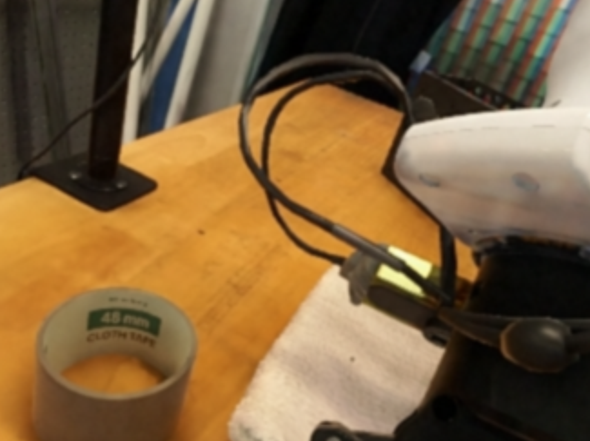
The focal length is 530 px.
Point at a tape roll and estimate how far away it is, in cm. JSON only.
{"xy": [82, 420], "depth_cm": 23.8}
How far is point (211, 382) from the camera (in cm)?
31.9
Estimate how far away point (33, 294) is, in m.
0.342
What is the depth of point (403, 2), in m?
0.984
